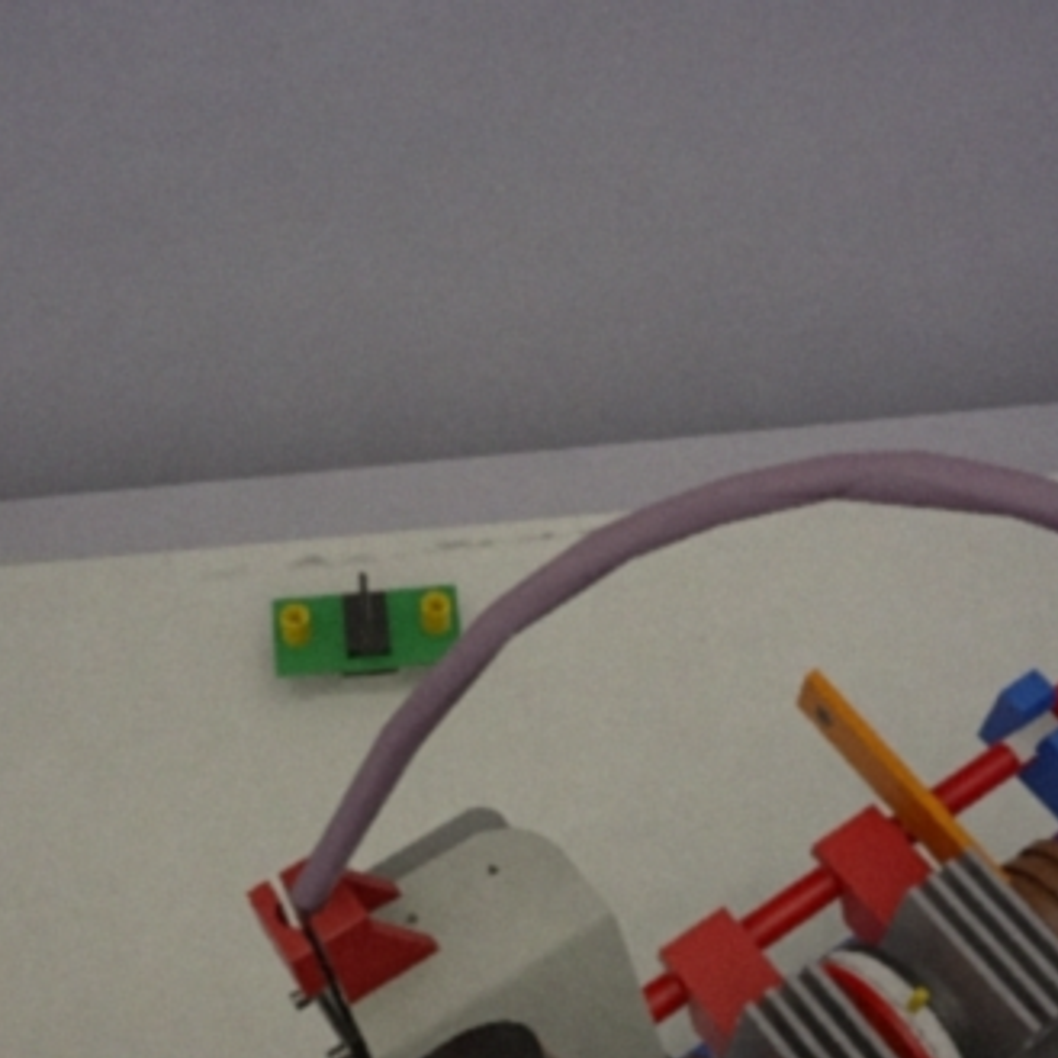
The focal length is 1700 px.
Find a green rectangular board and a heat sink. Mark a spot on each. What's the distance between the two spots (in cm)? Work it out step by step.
Green rectangular board: at (387, 635), depth ~ 75.3 cm
Heat sink: at (956, 956), depth ~ 49.5 cm
Gap across the image ~ 19.2 cm
Depth gap = 75.3 - 49.5 = 25.8 cm
Total distance = sqrt(gap across the image**2 + depth gap**2) = sqrt(19.2**2 + 25.8**2) = 32.2 cm
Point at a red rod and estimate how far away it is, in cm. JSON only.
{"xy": [998, 770], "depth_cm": 56.4}
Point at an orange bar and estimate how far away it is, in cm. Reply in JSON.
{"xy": [927, 824], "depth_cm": 53.8}
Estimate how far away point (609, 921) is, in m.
0.348
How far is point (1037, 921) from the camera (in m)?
0.496
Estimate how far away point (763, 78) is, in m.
0.697
